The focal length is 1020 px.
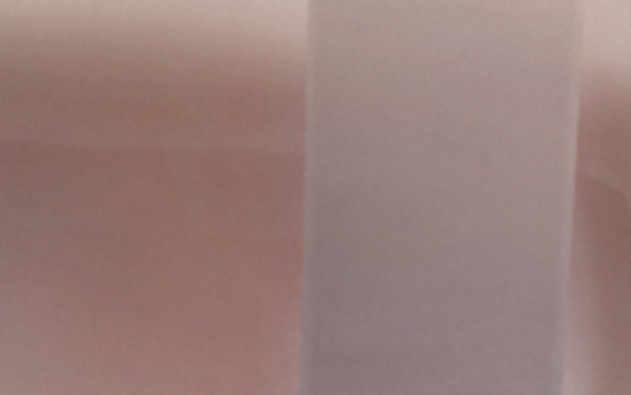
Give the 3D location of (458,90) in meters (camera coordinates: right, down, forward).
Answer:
(0.010, -0.007, 0.069)

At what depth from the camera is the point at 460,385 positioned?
0.063m

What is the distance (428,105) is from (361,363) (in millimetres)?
18

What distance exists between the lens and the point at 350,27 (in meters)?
0.070

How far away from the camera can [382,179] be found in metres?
0.066

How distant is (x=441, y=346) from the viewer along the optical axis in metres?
0.063

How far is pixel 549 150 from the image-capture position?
6.8 cm

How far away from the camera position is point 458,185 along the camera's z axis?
66 millimetres

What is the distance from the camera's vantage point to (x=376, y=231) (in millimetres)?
64

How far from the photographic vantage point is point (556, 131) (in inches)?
2.70

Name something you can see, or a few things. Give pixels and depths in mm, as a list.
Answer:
- translucent white packet (397, 361): 63 mm

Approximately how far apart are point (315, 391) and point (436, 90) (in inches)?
0.86

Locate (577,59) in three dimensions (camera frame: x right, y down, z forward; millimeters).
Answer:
(18, -10, 71)
